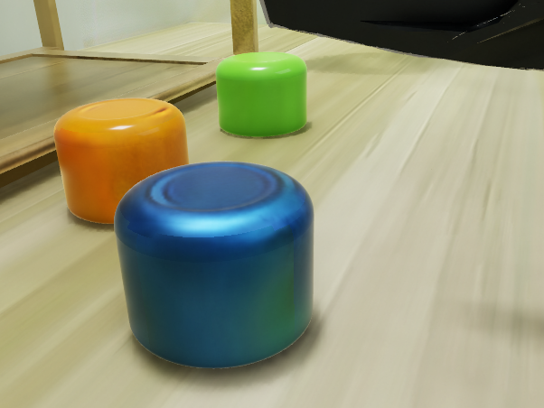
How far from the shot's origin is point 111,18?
2.254ft

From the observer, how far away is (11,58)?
0.475m

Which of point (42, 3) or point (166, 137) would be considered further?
point (42, 3)

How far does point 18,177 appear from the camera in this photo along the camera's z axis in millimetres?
247

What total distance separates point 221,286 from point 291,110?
0.653ft

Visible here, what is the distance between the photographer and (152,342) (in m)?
0.139

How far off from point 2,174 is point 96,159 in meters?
0.063

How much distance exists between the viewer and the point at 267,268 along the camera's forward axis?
12.9 centimetres

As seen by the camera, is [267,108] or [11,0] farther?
[11,0]

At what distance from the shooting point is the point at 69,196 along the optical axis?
21.8cm

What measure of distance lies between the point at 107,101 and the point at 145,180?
98mm

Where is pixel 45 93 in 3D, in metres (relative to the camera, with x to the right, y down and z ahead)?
(-0.145, -0.071, 0.356)

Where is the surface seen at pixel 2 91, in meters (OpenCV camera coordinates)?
(-0.177, -0.074, 0.365)

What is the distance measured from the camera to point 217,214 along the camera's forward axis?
128 millimetres

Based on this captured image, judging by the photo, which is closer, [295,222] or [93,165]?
[295,222]

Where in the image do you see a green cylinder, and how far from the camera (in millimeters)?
(268, 119), 308 millimeters

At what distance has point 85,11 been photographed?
644 millimetres

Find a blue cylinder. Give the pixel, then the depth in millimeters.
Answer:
(230, 297), 128 millimeters

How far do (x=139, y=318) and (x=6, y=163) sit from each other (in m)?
0.135
